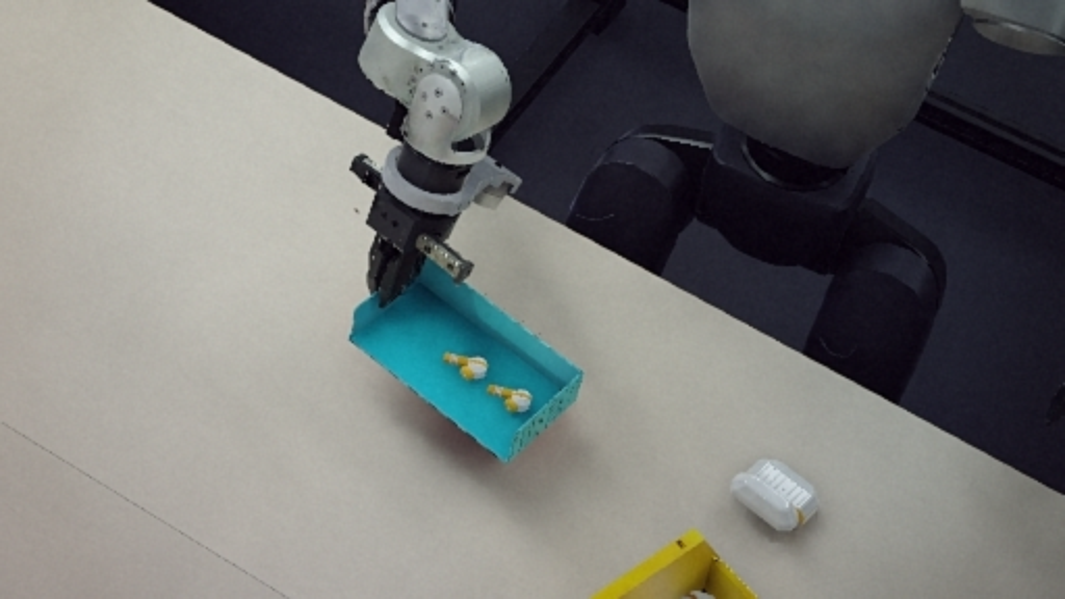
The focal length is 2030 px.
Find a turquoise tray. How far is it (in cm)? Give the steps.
Pixel: (431, 317)
Edges: (428, 401), (499, 310)
Apparent size = sqrt((499 - 428)^2 + (401 - 310)^2) = 115 px
Actual size: about 8.1 cm
Depth = focal length * actual size / apparent size = 2030 * 8.1 / 115 = 143.0 cm
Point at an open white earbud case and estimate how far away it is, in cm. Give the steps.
Pixel: (776, 502)
Edges: (747, 470), (808, 519)
Apparent size = sqrt((808 - 747)^2 + (519 - 470)^2) = 78 px
Actual size: about 5.5 cm
Depth = focal length * actual size / apparent size = 2030 * 5.5 / 78 = 143.1 cm
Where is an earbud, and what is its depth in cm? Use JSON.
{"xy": [516, 402], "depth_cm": 138.2}
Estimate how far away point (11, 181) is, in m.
1.549
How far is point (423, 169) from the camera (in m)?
1.321
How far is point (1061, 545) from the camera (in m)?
1.461
